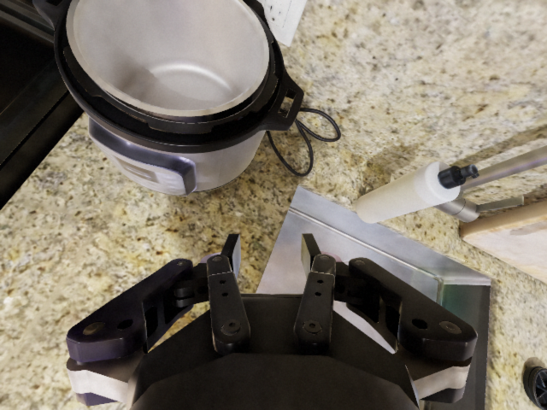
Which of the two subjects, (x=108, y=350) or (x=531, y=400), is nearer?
(x=108, y=350)

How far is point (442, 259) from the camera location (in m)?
0.578

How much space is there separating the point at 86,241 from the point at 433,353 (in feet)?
1.444

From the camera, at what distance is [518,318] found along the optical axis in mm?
537

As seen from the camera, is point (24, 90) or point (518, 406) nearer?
point (24, 90)

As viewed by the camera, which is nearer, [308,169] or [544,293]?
[308,169]

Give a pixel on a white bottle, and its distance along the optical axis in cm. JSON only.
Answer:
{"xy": [402, 197], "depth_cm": 37.9}

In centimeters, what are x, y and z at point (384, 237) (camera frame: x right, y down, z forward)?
(27.1, 8.1, 58.6)

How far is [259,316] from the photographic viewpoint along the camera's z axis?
89 mm

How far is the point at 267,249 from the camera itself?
431mm

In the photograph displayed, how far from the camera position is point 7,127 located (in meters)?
0.315

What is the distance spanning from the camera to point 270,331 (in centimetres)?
8.2

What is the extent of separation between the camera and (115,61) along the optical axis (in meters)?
0.307

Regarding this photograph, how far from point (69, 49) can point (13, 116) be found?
0.181 metres

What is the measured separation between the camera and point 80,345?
75mm

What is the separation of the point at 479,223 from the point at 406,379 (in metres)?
0.602

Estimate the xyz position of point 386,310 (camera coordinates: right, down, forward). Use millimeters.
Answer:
(50, 46, 105)

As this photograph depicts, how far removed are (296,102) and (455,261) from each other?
1.809 feet

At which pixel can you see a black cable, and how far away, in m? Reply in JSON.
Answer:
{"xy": [298, 123], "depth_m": 0.498}
